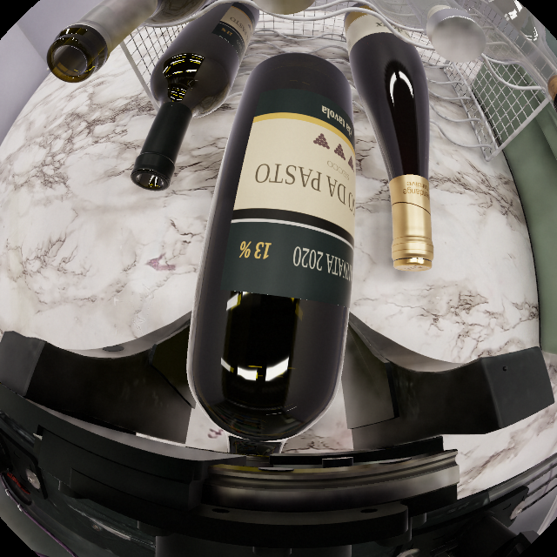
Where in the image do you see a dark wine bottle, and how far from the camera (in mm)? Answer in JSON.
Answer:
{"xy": [304, 110], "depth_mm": 99}

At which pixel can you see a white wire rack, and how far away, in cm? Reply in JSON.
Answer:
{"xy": [385, 22], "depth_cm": 9.9}

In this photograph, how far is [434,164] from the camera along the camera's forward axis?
0.201m

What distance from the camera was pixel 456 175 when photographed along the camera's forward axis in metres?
0.199

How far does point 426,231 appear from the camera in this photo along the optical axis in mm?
143

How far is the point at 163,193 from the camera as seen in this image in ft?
0.645

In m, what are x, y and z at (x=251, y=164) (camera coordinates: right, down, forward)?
(-0.011, -0.047, 0.097)

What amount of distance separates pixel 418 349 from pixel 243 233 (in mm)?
161

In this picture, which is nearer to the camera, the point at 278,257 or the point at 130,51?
the point at 278,257

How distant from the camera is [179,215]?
19.2cm

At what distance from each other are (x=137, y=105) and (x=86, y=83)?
0.196 metres

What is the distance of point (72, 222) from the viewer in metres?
0.195

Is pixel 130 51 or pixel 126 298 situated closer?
pixel 126 298

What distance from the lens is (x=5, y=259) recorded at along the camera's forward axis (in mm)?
190

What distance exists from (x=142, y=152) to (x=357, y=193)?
16.7 cm

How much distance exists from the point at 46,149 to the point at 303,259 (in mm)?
409

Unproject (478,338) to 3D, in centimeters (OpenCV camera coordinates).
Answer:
(17.6, 5.3, 17.0)

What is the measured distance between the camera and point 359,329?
10.7 cm

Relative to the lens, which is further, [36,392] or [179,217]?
[179,217]
